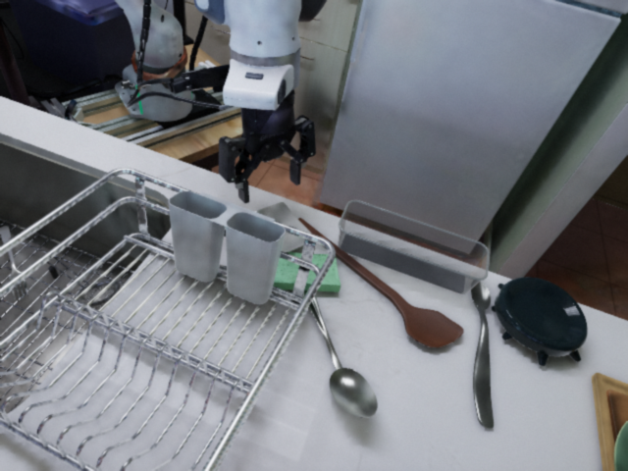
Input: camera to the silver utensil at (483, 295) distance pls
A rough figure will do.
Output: Close to 27 in.
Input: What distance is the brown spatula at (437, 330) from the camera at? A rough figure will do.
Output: Estimated at 25 in.
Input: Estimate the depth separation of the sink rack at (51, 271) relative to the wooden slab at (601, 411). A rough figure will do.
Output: 11 in behind.
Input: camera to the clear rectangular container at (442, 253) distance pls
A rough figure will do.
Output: 28 in from the camera.
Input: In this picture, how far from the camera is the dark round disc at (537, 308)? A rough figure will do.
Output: Roughly 26 in from the viewpoint.
